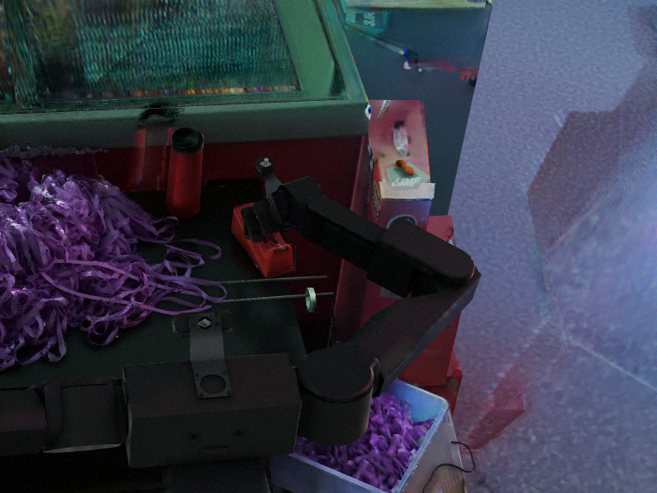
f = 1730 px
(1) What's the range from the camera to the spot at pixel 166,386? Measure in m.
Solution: 2.64 m
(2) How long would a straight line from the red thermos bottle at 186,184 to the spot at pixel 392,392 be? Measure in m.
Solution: 0.65 m
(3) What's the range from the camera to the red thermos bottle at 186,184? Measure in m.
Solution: 3.29 m
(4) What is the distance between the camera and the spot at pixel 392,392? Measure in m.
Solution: 3.58 m
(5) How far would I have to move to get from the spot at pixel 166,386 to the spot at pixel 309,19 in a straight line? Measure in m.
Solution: 1.19 m
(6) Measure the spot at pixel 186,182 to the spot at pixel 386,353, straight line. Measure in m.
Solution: 0.68 m
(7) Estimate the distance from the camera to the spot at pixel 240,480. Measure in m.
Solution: 2.67 m
